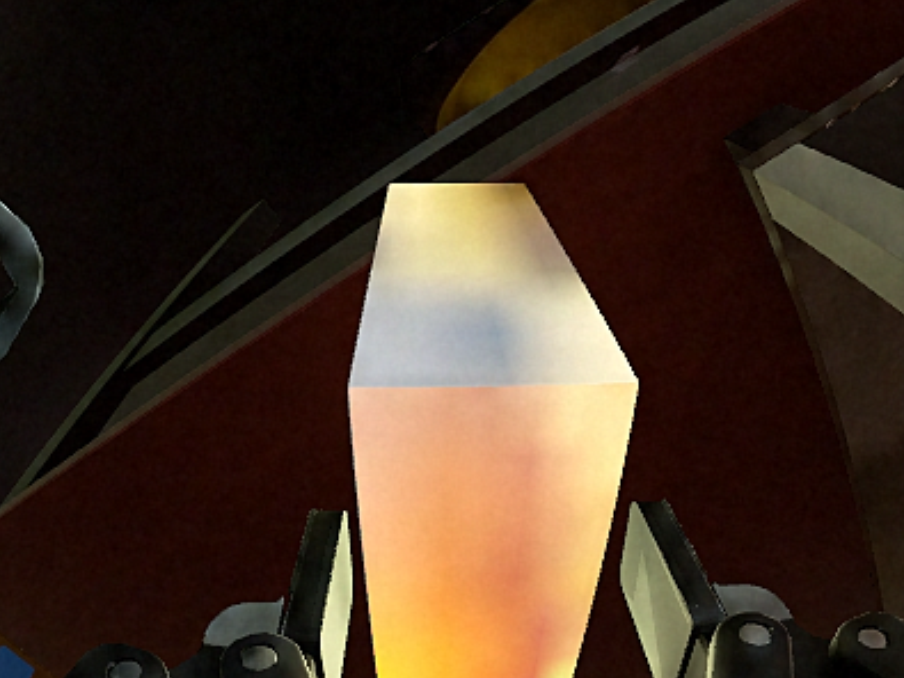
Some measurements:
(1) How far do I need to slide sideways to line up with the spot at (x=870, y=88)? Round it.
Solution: Approximately 11 cm right.
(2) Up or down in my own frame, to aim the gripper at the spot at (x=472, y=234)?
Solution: Shift up.
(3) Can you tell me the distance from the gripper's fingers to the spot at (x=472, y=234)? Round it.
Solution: I estimate 7 cm.
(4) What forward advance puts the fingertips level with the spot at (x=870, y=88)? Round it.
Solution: Close to 5 cm.
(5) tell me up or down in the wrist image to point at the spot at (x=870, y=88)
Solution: Camera frame says up.
